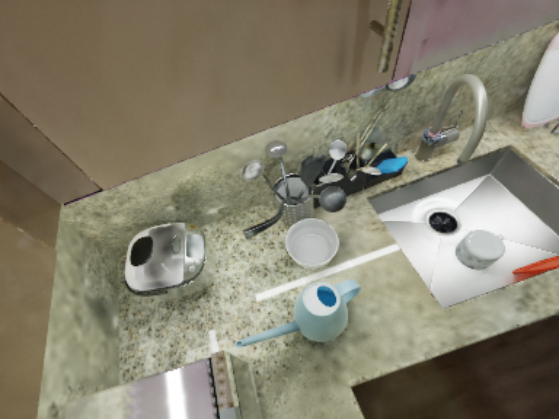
Query: How far does the camera sit from the large steel spoon at 272,152?
A: 766 millimetres B: 473 millimetres
Result: A: 766 millimetres
Query: How far off is the light blue spouted container at 318,317 from the white cutting board at 549,90?
A: 226 millimetres B: 1022 millimetres C: 2174 millimetres D: 480 millimetres
Result: B: 1022 millimetres
Query: Please compute the straight-line distance between the bowl at 304,237 and the large steel spoon at 272,152.
A: 215 millimetres B: 315 millimetres
Result: B: 315 millimetres
